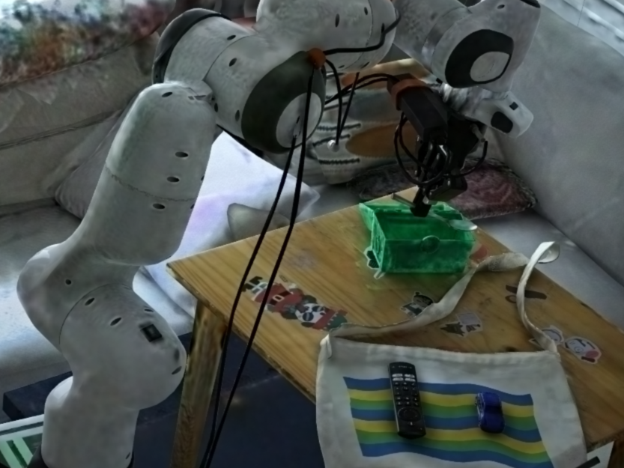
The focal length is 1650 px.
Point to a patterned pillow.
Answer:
(94,18)

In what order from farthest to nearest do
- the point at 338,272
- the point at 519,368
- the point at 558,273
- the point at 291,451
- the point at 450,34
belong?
the point at 558,273 > the point at 291,451 > the point at 338,272 > the point at 519,368 > the point at 450,34

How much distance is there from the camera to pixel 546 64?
3.626 meters

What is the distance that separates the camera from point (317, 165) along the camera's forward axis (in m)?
3.710

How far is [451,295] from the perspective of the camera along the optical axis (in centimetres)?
237.7

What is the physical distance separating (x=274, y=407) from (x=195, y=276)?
2.240 feet

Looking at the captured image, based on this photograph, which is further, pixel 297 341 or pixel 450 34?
pixel 297 341

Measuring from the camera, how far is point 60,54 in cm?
348.1

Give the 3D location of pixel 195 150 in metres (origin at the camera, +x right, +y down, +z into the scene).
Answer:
(-0.126, -0.090, 1.794)

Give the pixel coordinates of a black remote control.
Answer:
(404, 371)

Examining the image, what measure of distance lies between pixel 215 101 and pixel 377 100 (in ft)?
6.164

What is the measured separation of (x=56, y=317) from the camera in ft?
6.163

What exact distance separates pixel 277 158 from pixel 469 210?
0.465m

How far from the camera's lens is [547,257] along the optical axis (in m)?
2.564

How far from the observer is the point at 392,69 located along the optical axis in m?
3.727

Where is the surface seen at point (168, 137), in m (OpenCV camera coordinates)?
(-0.154, -0.104, 1.777)

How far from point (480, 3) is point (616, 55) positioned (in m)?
1.494

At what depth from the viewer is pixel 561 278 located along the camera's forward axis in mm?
3449

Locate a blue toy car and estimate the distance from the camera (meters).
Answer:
[491, 403], 2.136 meters
